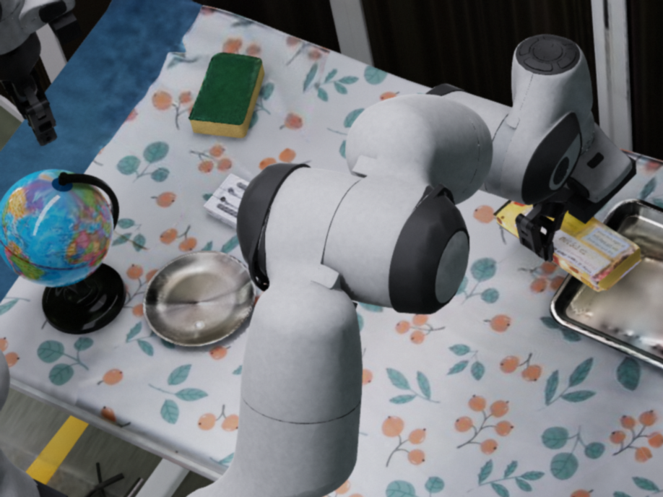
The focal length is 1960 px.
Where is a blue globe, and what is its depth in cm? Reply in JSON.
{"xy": [50, 204], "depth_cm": 231.5}
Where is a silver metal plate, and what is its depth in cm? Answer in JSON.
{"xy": [210, 282], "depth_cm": 248.8}
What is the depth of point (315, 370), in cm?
171.3
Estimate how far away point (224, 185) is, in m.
2.553
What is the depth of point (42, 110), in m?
2.133
